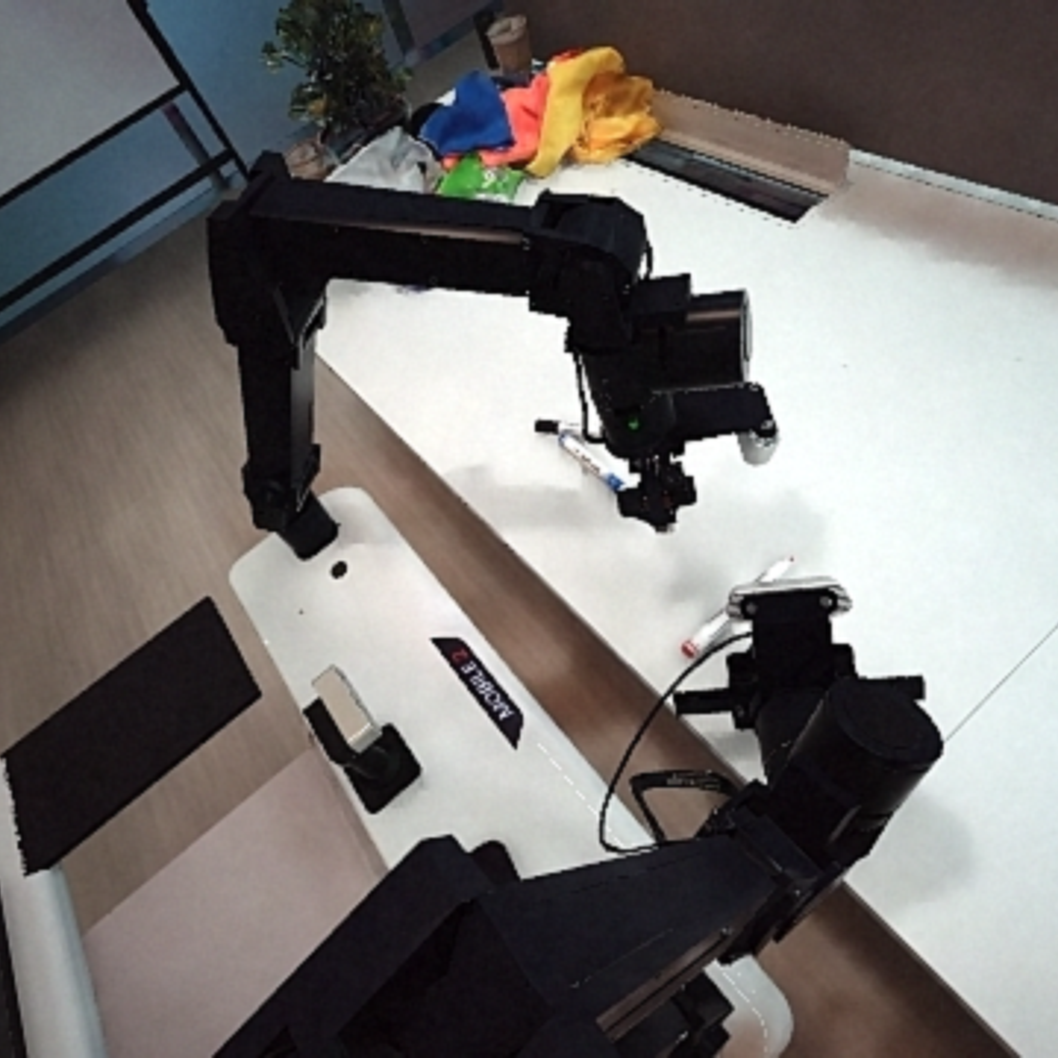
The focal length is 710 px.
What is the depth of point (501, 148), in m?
1.087
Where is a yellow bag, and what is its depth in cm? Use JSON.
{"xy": [592, 127], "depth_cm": 111.3}
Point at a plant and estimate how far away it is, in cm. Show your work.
Position in the image: (345, 116)
Edges: (291, 100), (384, 51)
Span in pixels = √((384 - 291)² + (100 - 51)²) = 105 px
Physical span ≈ 16.5 cm
Depth = focal length × physical span / span in pixels = 710 × 16.5 / 105 = 111.6 cm
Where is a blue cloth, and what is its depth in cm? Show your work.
Position in the image: (454, 121)
Edges: (429, 118), (505, 108)
Span in pixels = √((505 - 429)² + (118 - 108)²) = 77 px
Physical span ≈ 12.1 cm
Depth = focal length × physical span / span in pixels = 710 × 12.1 / 77 = 111.6 cm
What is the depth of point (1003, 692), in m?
0.545
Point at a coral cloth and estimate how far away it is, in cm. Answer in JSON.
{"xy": [530, 113], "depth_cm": 112.7}
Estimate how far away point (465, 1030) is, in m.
0.202
